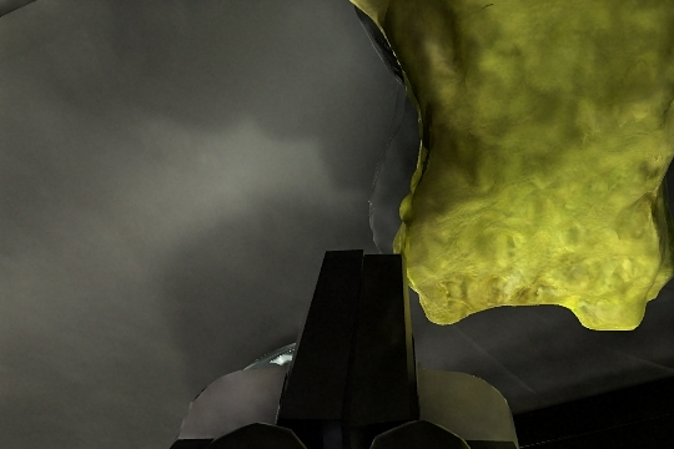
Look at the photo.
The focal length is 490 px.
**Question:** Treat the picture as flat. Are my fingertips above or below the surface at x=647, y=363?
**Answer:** Above

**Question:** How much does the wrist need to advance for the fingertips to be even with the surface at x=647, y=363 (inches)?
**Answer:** ~2.1 in

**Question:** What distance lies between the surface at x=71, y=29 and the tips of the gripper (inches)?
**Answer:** ~2.9 in

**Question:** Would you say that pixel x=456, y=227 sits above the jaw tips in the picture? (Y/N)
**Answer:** Y

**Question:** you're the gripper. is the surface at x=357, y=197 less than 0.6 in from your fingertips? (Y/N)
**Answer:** N

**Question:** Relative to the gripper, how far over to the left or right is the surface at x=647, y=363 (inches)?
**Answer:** Right 3.7 in

